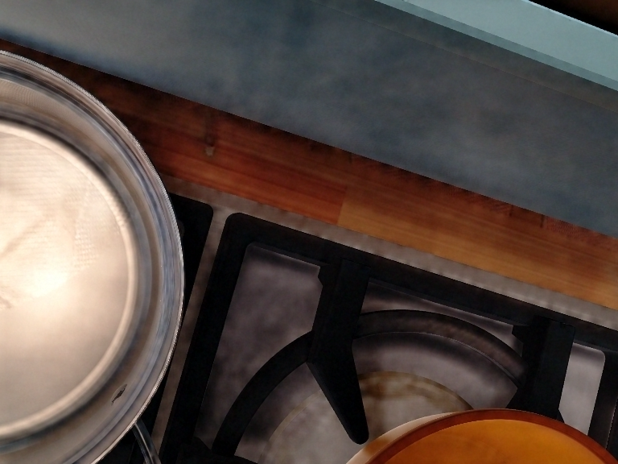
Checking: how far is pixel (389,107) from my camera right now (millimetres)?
111

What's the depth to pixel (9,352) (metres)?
0.173

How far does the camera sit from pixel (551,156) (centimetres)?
11.1

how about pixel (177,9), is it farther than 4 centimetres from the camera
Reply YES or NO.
YES

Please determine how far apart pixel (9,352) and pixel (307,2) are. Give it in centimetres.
13.5

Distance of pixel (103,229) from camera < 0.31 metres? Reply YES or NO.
YES

